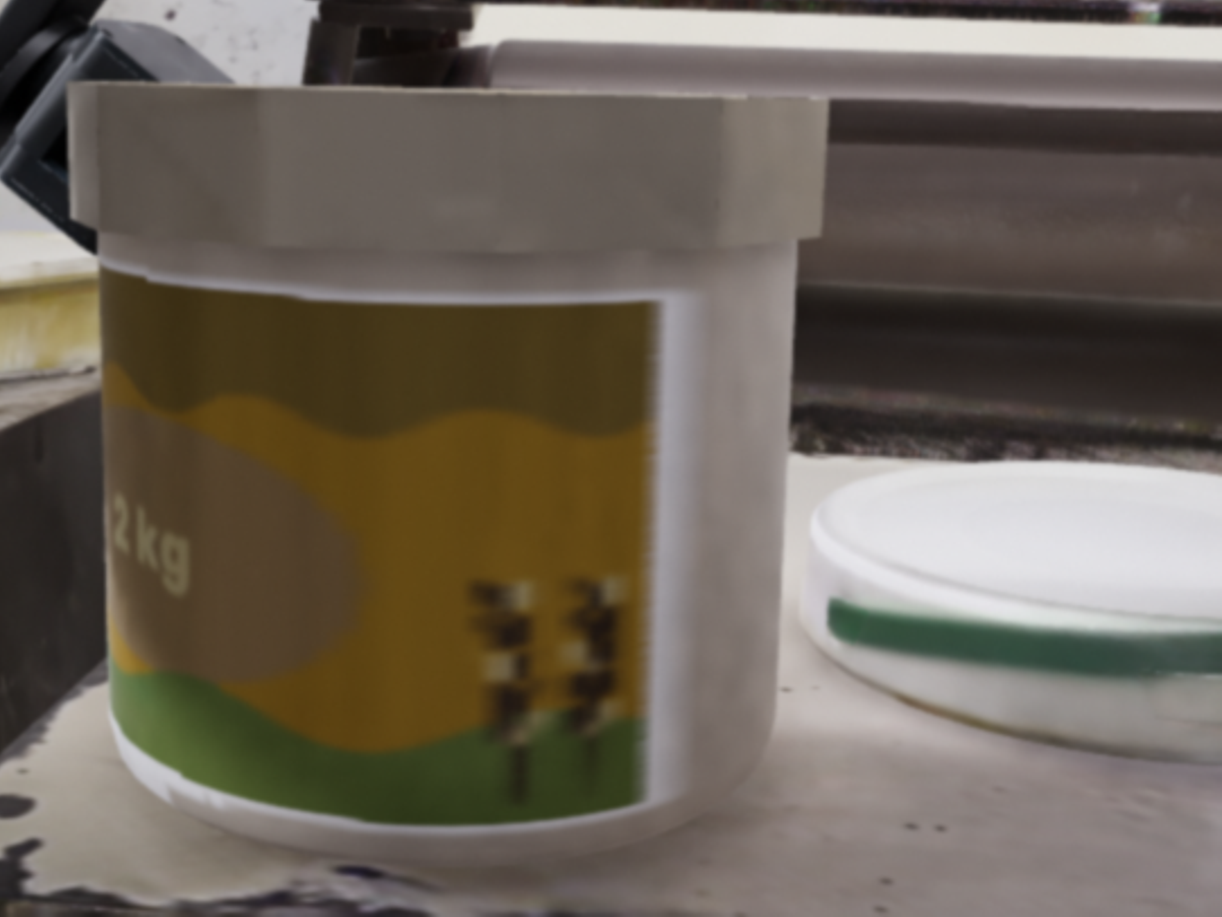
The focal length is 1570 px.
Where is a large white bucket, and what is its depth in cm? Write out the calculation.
Location: (380, 581)
Endpoints: (431, 866), (447, 88)
Size in pixels = √((447 − 431)² + (866 − 88)²) = 778 px
True size ≈ 13.8 cm
Depth = focal length × true size ÷ size in pixels = 1570 × 13.8 ÷ 778 = 27.8 cm
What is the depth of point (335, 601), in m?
0.277
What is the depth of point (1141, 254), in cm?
57.2
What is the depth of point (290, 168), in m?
0.262
